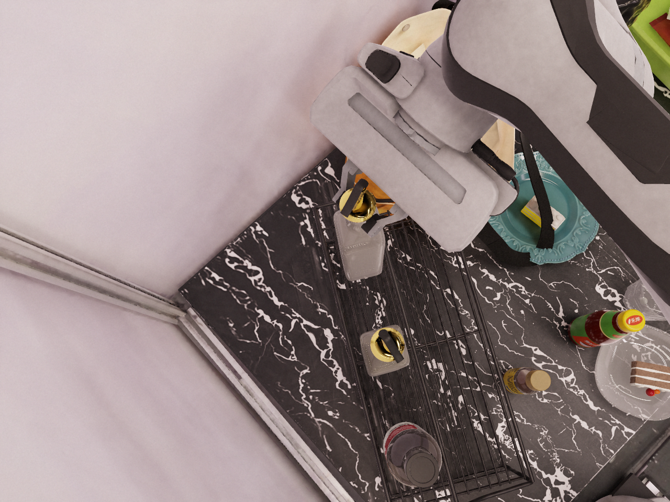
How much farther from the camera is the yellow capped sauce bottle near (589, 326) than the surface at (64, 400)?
16in
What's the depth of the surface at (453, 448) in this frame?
37in
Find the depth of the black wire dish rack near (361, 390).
29in
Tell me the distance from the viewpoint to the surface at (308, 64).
32in
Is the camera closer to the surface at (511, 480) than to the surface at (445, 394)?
Yep
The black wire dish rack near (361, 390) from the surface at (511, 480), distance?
10in
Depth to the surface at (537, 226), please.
40in
